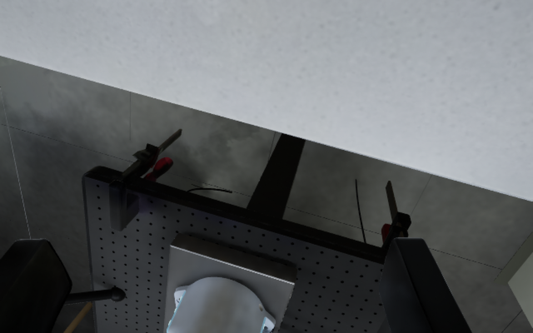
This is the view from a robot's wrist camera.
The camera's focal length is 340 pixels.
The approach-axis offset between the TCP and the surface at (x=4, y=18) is 29.6cm.
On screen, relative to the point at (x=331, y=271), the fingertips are higher.
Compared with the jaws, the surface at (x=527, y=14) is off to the right.
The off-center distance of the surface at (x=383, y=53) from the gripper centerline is 11.1cm right.
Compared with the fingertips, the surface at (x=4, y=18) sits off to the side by 25.5cm left.
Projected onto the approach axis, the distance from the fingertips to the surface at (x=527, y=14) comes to 20.3cm.
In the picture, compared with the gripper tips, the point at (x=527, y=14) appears higher.
